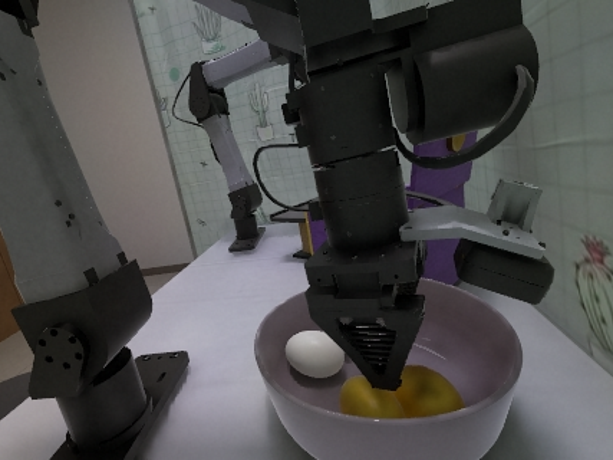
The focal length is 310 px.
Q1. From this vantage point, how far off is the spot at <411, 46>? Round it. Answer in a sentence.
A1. The distance between the lens and the spot at <411, 46> is 0.18 meters.

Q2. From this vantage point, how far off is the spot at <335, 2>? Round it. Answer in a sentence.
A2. The distance between the lens and the spot at <335, 2> is 0.16 meters.

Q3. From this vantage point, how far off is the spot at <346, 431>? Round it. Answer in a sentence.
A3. The distance between the lens and the spot at <346, 431> is 0.19 meters.

